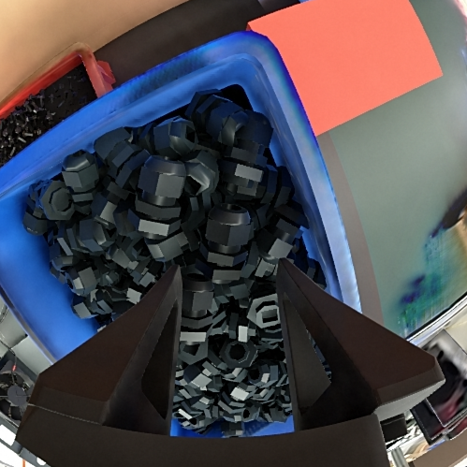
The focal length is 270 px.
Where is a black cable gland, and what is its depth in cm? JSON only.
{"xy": [233, 226], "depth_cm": 10.7}
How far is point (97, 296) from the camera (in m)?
0.153
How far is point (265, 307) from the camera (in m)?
0.126
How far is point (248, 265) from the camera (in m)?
0.131
